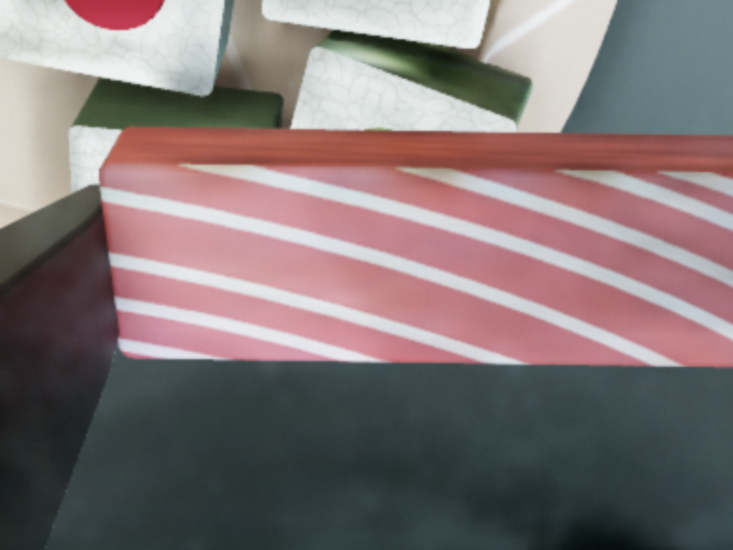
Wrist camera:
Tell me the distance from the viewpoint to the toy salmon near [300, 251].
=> 10.1 cm
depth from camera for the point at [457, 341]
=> 10.7 cm
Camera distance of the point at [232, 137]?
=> 10.1 cm
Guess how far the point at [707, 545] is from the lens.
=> 27.1 cm
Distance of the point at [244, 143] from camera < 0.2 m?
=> yes
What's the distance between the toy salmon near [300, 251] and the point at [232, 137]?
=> 1.5 cm
